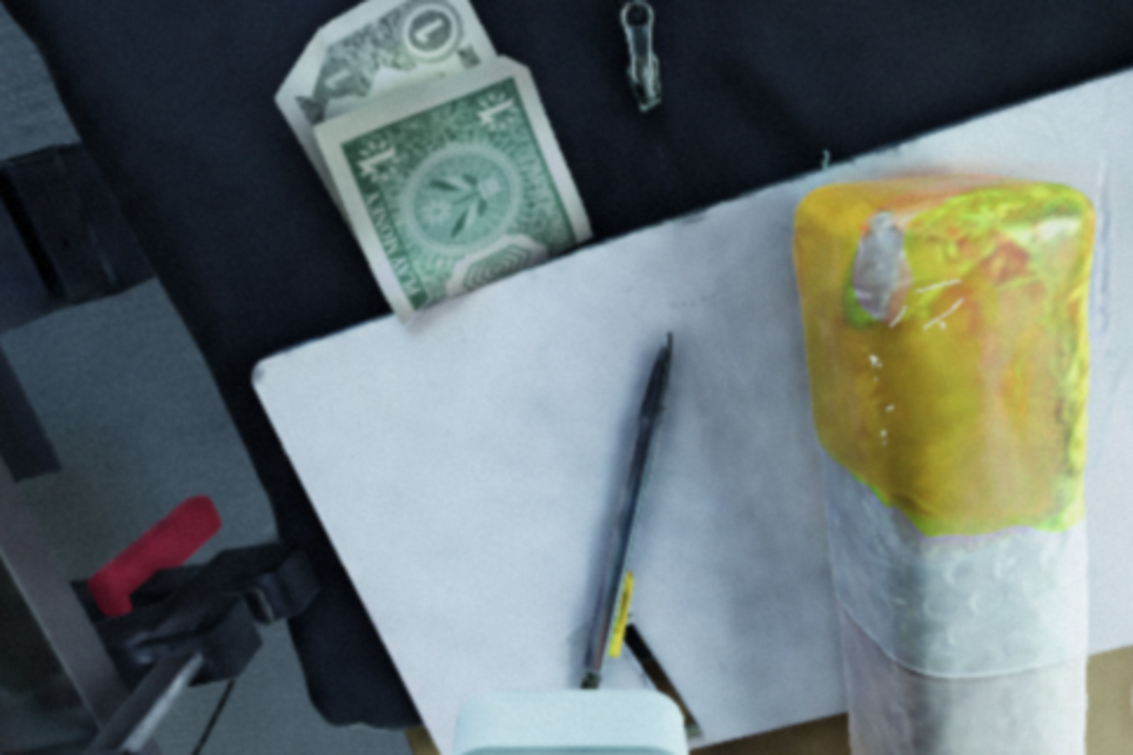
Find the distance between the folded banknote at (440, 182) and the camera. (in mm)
252 millimeters

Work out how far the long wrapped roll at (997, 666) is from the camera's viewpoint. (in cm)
22.9 centimeters

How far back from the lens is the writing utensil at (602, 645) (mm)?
299 millimeters

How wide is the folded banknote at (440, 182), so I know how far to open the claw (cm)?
7.1 centimeters

